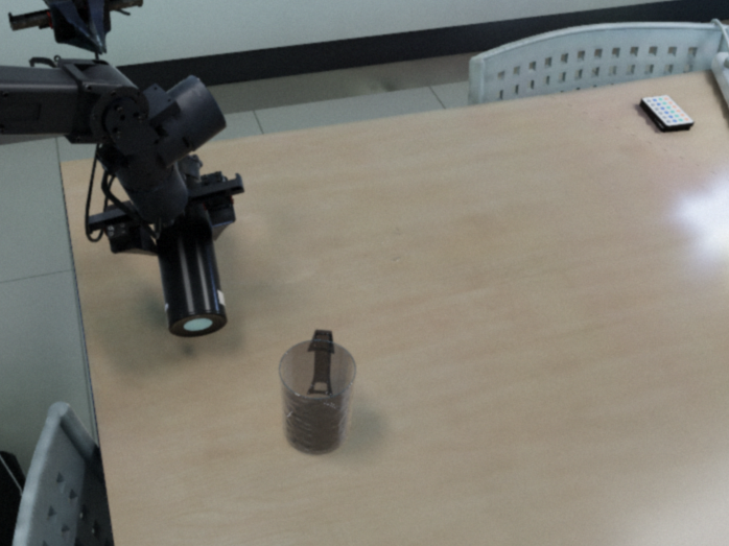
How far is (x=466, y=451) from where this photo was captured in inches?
35.49

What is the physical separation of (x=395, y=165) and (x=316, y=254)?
0.229 metres

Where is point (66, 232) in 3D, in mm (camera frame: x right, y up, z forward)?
(-783, 107, 2225)

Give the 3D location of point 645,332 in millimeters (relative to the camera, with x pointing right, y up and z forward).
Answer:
(344, -73, 1041)

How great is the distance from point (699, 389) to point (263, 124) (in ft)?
6.189

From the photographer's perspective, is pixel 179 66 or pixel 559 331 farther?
pixel 179 66

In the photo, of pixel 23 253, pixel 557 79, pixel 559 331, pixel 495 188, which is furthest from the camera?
pixel 23 253

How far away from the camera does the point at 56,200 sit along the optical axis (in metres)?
2.314

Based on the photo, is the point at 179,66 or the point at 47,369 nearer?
the point at 47,369

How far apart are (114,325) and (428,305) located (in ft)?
1.248

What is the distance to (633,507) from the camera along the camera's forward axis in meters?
0.863

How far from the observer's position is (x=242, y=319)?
3.351 feet

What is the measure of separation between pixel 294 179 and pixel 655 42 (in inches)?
29.41

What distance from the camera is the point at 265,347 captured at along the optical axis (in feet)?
3.255

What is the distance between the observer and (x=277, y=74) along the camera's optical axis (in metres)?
2.813

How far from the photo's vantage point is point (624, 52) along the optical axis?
152.8 centimetres

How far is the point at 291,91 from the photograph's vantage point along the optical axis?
9.101 feet
